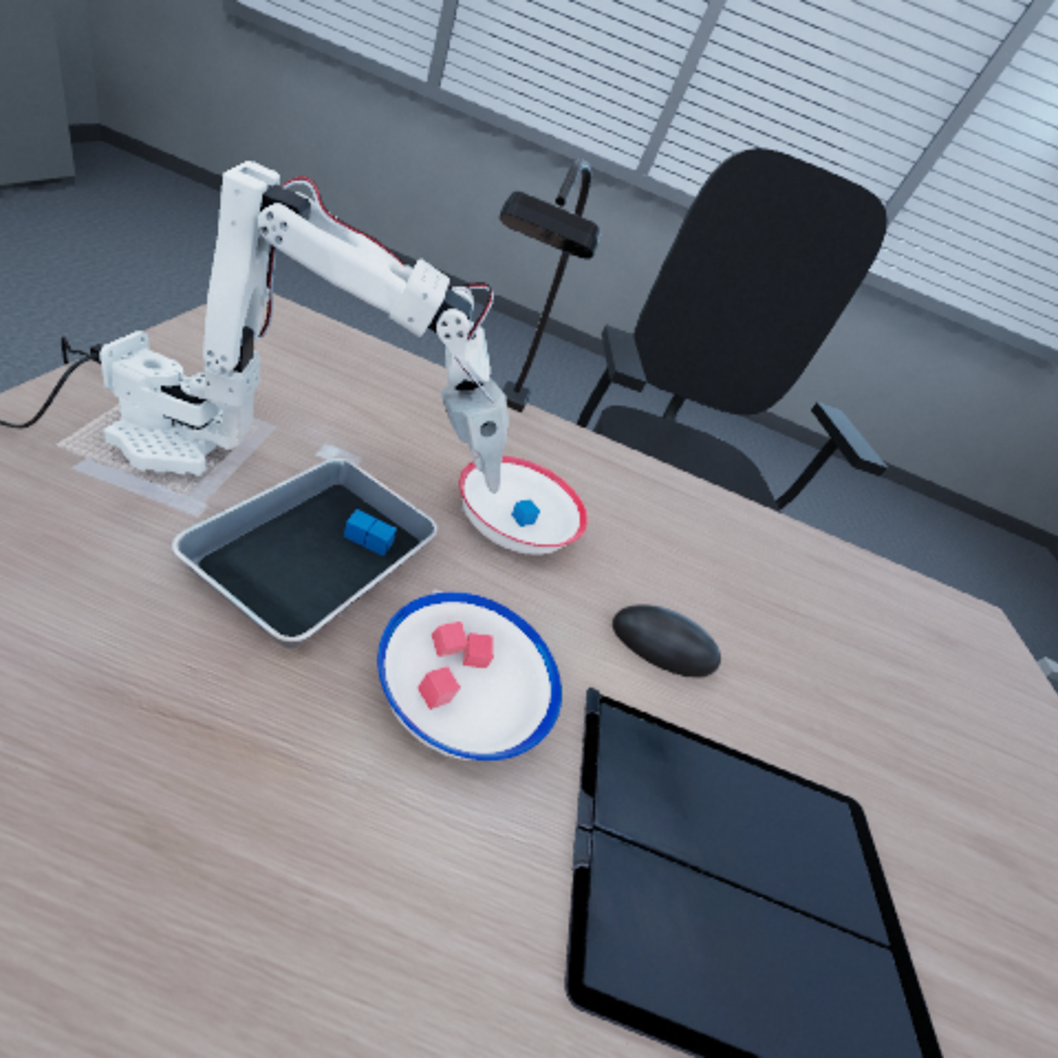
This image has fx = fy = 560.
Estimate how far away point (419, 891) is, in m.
0.334
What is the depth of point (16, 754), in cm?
32.2
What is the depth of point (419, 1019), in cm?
29.2
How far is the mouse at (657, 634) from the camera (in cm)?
51.2
